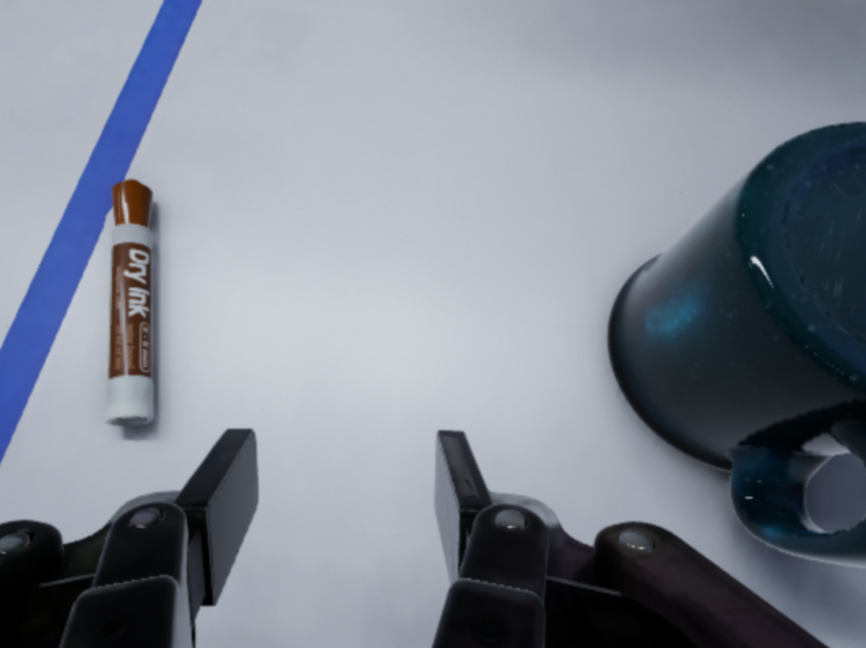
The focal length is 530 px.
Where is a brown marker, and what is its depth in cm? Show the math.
Location: (124, 359)
Edge pixels: (129, 224), (129, 425)
Size in the image = 425 - 224 = 201 px
Actual size: about 9.2 cm
Distance = focal length * actual size / size in the image = 530 * 9.2 / 201 = 24.3 cm
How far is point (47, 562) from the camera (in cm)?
8.1
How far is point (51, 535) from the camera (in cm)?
8.4
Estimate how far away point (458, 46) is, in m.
0.302
